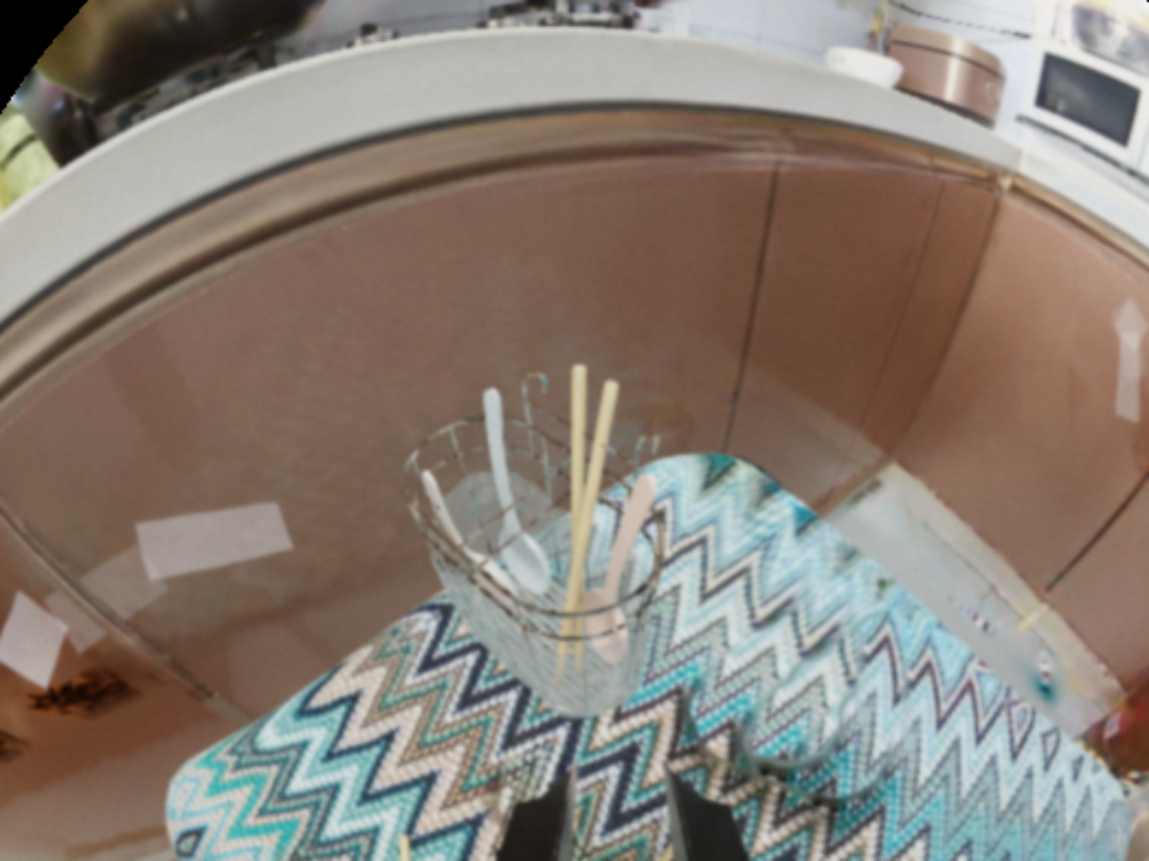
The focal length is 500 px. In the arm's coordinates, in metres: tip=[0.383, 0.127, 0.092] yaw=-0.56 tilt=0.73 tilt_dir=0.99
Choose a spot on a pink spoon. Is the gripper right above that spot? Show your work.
Pink spoon: pixel (625, 539)
Where the gripper would land: (613, 819)
Offset right in the image ≈ 0.003 m
Offset up in the image ≈ 0.116 m
Image right, in the arm's axes = (cos(yaw), sin(yaw)) = (cos(-0.56), sin(-0.56)) = (0.847, -0.531)
Image up, in the arm's axes = (-sin(yaw), cos(yaw)) = (0.531, 0.847)
Move = offset right × image right + offset up × image up = 0.003 × (0.847, -0.531) + 0.116 × (0.531, 0.847) = (0.064, 0.097) m
Target = tip + move = (0.383, 0.127) + (0.064, 0.097) = (0.447, 0.224) m
Length of the move = √(0.064² + 0.097²) = 0.116 m
Lined up (within 0.02 m)? 0.116 ≥ 0.02, so no
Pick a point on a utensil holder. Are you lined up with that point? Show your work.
Utensil holder: pixel (539, 662)
Where the gripper would land: (613, 819)
Offset right in the image ≈ -0.039 m
Offset up in the image ≈ 0.069 m
Image right, in the arm's axes = (cos(yaw), sin(yaw)) = (cos(-0.56), sin(-0.56)) = (0.847, -0.531)
Image up, in the arm's axes = (-sin(yaw), cos(yaw)) = (0.531, 0.847)
Move = offset right × image right + offset up × image up = -0.039 × (0.847, -0.531) + 0.069 × (0.531, 0.847) = (0.004, 0.079) m
Target = tip + move = (0.383, 0.127) + (0.004, 0.079) = (0.387, 0.206) m
Length of the move = √(0.004² + 0.079²) = 0.079 m
Lined up (within 0.02 m)? 0.079 ≥ 0.02, so no
